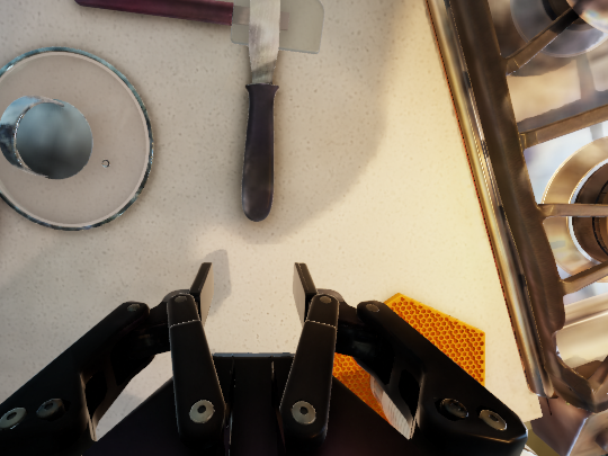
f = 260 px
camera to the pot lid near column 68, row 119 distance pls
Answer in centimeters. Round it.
19 centimeters
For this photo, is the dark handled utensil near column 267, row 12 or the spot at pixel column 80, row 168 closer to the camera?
The spot at pixel column 80, row 168
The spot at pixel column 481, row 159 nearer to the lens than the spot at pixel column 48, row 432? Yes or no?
No
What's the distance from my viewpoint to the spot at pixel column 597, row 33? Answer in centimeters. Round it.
33 centimeters
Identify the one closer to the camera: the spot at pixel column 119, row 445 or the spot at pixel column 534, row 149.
The spot at pixel column 119, row 445
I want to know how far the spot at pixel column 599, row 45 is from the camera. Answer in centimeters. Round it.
34 centimeters
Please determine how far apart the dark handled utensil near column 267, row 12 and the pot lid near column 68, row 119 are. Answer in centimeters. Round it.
20 centimeters
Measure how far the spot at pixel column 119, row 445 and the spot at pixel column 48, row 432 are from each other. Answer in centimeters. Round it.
2 centimeters
